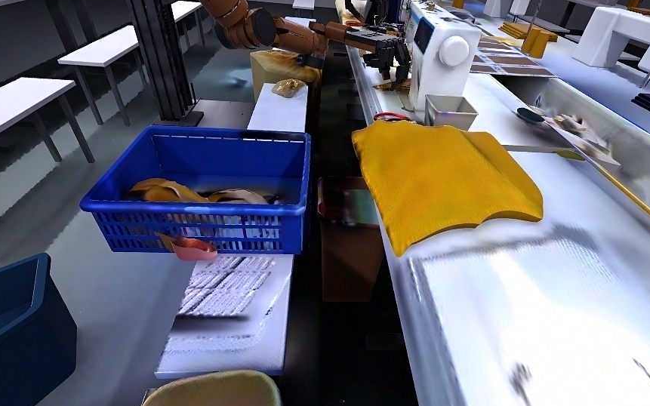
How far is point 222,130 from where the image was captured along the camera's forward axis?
44.84 inches

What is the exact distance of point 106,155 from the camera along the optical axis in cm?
213.6

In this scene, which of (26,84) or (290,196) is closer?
(290,196)

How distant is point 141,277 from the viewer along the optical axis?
1412mm

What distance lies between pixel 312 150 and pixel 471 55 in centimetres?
148.5

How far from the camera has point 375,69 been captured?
1.333m

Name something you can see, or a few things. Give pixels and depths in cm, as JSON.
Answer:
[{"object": "large yellow cloth", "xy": [423, 176], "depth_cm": 67.8}, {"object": "blue plastic crate", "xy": [286, 198], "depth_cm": 114.0}, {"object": "white sewing machine handwheel", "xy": [455, 49], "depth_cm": 87.0}]

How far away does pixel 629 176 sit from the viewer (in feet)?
3.285

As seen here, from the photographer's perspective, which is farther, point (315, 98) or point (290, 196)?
point (315, 98)

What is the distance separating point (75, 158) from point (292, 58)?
1422 millimetres

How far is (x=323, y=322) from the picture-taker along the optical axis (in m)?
1.268

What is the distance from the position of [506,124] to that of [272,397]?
96.7 centimetres

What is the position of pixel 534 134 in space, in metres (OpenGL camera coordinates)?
(0.614, 0.199, -0.942)

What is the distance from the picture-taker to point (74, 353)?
3.717 feet

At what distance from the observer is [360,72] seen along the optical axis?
130.8 centimetres

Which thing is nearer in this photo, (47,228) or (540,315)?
(540,315)

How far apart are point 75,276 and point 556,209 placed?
1.691 meters

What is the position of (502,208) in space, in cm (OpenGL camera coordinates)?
(34.3, -1.1, -61.8)
